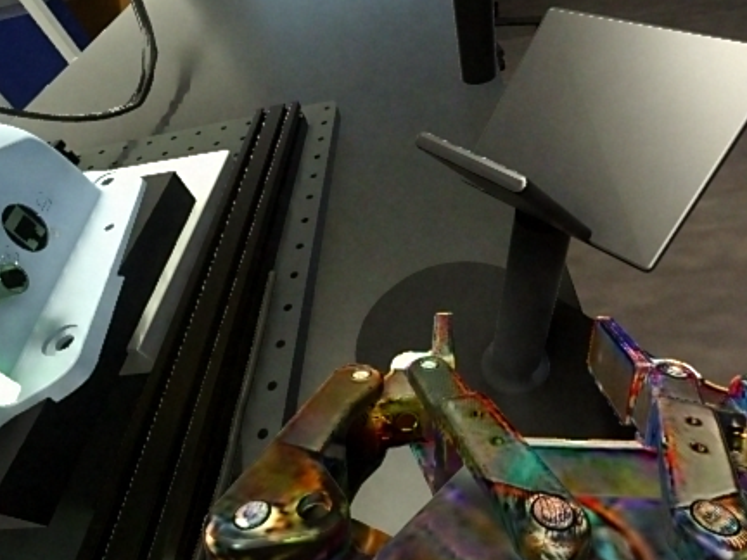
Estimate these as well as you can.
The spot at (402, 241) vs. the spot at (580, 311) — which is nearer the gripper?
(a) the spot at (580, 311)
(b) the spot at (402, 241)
a
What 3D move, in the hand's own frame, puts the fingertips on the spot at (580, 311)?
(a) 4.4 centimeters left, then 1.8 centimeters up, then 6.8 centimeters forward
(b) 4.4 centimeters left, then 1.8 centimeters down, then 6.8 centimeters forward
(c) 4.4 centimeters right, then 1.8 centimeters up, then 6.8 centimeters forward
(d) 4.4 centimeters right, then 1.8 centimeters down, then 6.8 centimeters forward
d
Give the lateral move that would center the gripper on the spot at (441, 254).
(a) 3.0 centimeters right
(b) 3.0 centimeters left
b
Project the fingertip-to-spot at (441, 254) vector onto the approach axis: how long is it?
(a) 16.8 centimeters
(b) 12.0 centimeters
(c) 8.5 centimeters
b
